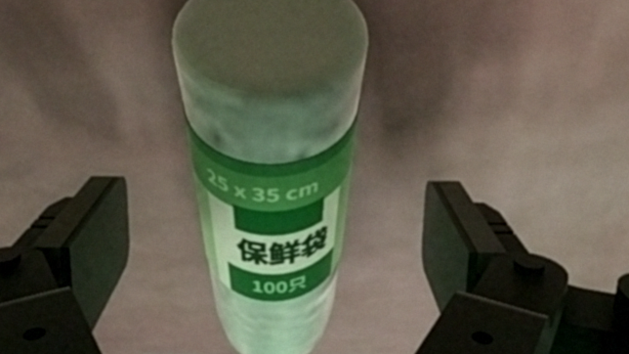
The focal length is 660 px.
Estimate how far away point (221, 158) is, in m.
0.121
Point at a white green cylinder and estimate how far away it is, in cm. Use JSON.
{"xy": [282, 134], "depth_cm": 11.3}
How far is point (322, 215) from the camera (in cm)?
13.7
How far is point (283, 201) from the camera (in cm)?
12.8
